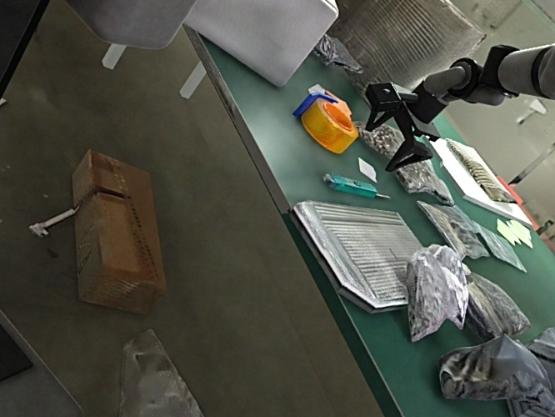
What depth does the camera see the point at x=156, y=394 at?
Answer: 1.336 metres
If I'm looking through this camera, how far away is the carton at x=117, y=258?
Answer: 1.439 metres
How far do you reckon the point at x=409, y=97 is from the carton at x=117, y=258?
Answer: 0.888 metres
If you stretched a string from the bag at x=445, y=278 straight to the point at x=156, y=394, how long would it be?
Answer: 0.847 metres
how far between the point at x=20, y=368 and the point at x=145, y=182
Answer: 0.825 metres
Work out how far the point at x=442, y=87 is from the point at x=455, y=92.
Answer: 0.022 metres
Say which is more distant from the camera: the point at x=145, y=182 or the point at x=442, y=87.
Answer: the point at x=145, y=182
